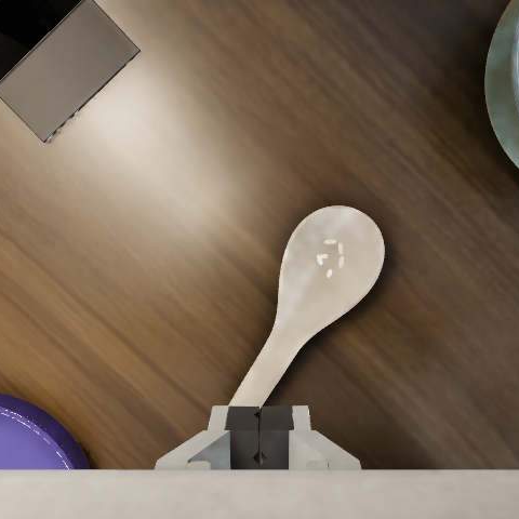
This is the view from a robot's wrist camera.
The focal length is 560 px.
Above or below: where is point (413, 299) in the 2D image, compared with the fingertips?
Point (413, 299) appears above the fingertips in the 2D image.
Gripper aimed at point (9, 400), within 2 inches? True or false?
False
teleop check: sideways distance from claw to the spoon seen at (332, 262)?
Estimate: 1.1 inches right.
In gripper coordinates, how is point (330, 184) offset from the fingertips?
Travel 1.1 inches right, 2.8 inches up and 2.4 inches forward.
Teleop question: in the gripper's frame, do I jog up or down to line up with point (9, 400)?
In the gripper's own frame, pointing straight at point (9, 400) requires the gripper to move down.
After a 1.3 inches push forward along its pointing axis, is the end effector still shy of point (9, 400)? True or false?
True
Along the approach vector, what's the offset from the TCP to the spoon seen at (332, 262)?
The spoon seen at (332, 262) is 2.2 inches ahead.
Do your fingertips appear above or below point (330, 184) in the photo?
In the photo, the fingertips are below point (330, 184).
